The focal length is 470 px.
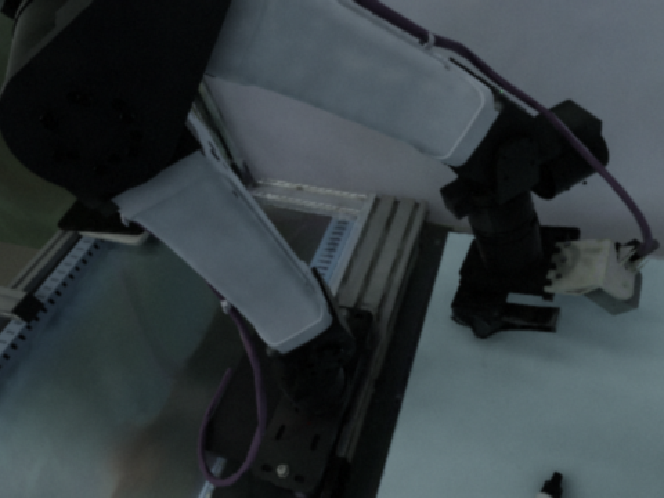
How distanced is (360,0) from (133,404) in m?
0.515

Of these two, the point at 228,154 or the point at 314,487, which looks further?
the point at 228,154

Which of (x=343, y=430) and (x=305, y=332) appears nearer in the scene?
(x=305, y=332)

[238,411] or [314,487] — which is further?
[238,411]

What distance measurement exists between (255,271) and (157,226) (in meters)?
0.075

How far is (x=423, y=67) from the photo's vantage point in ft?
0.850

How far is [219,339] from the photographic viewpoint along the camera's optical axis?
60.2cm

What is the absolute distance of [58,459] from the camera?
21.66 inches

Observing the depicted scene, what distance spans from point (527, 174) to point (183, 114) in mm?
240

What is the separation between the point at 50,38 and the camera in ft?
0.584

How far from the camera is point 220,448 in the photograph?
0.490m

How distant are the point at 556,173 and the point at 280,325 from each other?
0.826 ft

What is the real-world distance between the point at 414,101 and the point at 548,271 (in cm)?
23.8

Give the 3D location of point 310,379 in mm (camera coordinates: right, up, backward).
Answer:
(-17, -113, -410)

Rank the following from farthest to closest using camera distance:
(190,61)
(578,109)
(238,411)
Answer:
(238,411)
(578,109)
(190,61)

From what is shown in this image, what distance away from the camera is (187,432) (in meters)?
0.534

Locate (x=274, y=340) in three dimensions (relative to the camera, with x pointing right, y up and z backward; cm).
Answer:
(-4.3, -7.1, -36.8)

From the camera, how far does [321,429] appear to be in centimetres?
47.3

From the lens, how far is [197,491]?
0.490 m

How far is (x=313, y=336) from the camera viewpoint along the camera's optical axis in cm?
37.9

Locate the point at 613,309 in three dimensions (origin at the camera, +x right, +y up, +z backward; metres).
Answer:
(0.243, -0.052, -0.385)

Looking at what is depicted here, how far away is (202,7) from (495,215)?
274mm

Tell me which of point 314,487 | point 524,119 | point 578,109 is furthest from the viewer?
point 314,487
